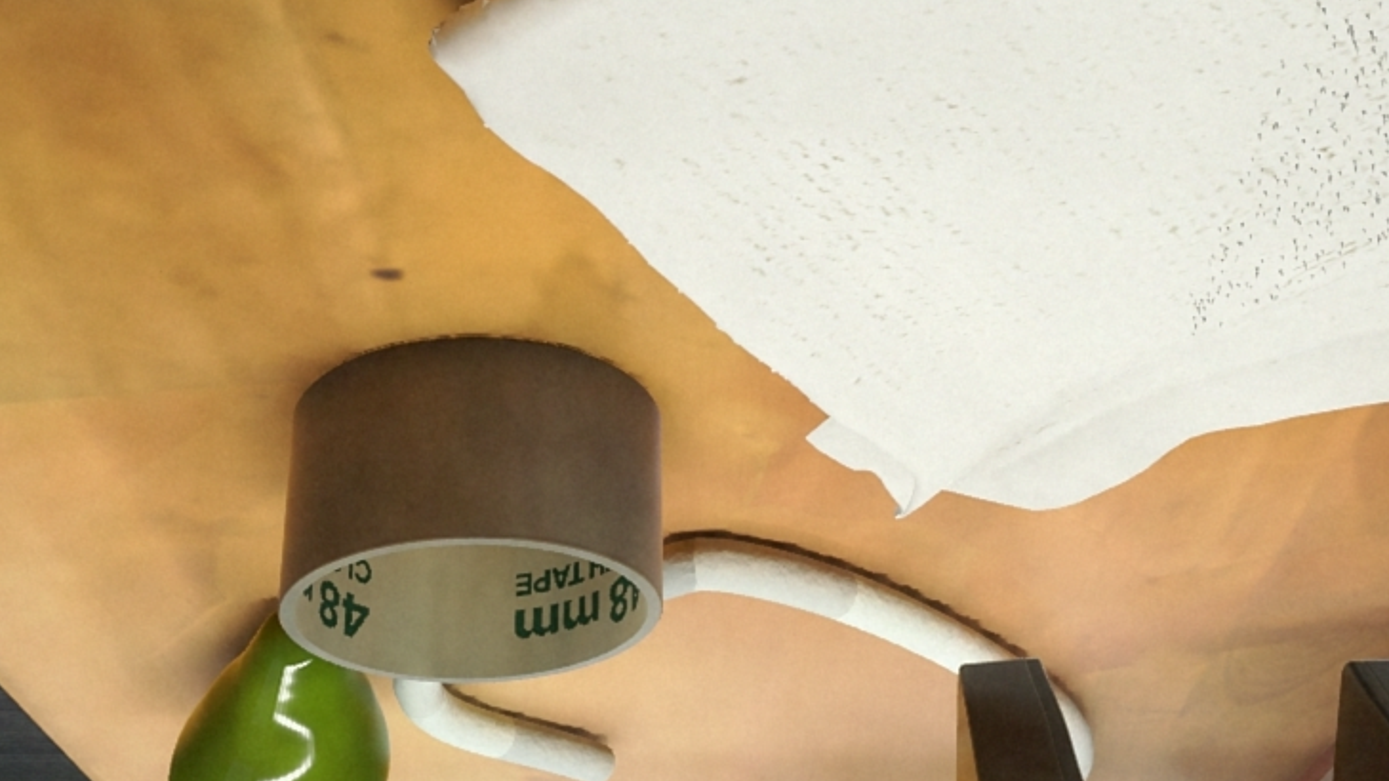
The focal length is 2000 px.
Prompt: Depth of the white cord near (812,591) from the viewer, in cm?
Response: 54.5 centimetres

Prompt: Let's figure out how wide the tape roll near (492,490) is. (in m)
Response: 0.082 metres

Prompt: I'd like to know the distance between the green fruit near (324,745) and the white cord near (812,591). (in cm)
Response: 14.7 centimetres

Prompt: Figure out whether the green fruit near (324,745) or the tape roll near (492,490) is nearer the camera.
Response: the tape roll

